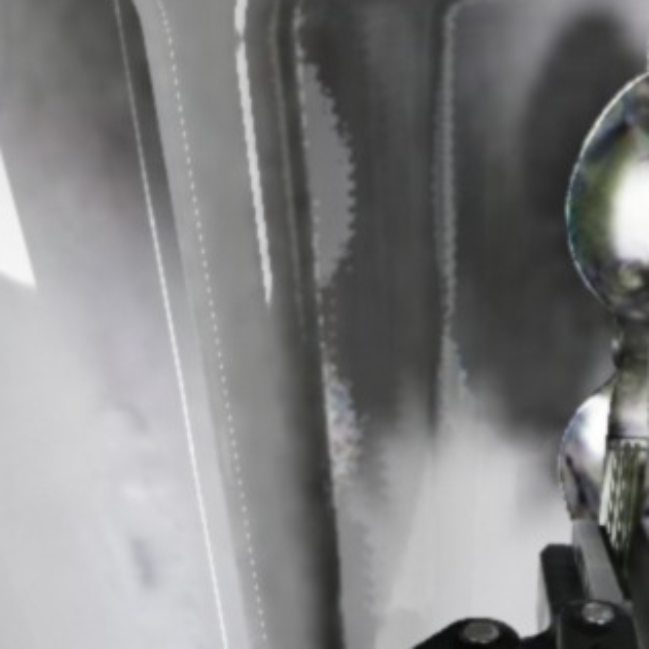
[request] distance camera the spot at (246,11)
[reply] 3.0 inches
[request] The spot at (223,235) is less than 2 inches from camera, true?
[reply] nope
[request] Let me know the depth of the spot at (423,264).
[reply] 5.7 inches
